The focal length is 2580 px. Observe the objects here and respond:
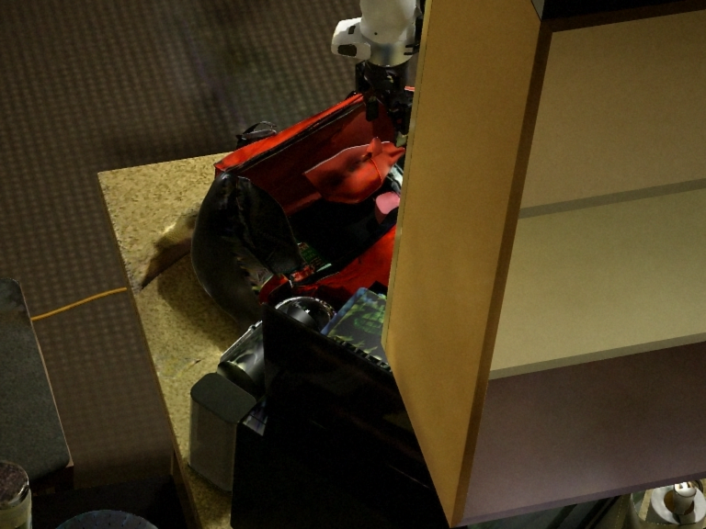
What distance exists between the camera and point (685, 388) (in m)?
3.484

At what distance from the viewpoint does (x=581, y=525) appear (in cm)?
371.9

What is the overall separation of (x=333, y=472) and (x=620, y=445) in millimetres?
511

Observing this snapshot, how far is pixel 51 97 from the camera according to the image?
581.0 centimetres

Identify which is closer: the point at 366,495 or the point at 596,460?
the point at 596,460

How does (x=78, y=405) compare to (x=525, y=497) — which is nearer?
(x=525, y=497)

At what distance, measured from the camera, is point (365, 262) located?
14.071 feet

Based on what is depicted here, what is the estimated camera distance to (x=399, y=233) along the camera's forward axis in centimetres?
333.7

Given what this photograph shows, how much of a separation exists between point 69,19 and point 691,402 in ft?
9.341

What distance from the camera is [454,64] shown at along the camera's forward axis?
9.751ft

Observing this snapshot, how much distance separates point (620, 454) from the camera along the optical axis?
3404mm

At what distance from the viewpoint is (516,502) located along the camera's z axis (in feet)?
10.960

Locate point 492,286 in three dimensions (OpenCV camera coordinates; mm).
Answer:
(160, 25, 2968)

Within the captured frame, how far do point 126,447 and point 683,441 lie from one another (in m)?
1.977

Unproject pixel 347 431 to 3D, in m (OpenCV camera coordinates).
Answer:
(-0.009, 0.242, 3.743)

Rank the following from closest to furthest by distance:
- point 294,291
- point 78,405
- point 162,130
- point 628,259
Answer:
point 628,259 → point 294,291 → point 78,405 → point 162,130

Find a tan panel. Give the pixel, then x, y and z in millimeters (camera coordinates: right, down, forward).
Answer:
(390,288), at (50, 32, 3429)

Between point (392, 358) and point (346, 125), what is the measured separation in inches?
39.91
